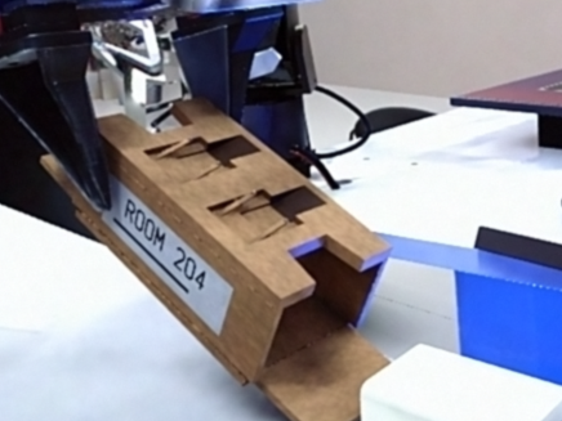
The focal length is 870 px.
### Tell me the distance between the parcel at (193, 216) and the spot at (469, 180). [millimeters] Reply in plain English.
Around 390 mm, point to point.

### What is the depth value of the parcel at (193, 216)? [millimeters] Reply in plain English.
The depth is 351 mm.

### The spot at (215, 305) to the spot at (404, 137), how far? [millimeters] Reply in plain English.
I get 538 mm.

